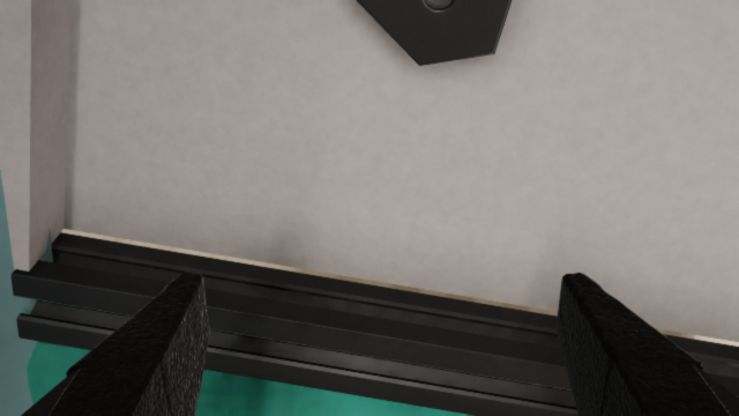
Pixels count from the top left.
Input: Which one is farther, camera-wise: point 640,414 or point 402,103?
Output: Point 402,103.
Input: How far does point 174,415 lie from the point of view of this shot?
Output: Approximately 4.7 inches.
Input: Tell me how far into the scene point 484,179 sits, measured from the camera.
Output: Approximately 7.5 inches.
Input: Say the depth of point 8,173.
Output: Approximately 7.1 inches.
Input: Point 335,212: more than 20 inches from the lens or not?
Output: No.
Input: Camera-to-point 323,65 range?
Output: Approximately 7.1 inches.
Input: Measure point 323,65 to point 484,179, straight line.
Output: Approximately 1.8 inches.
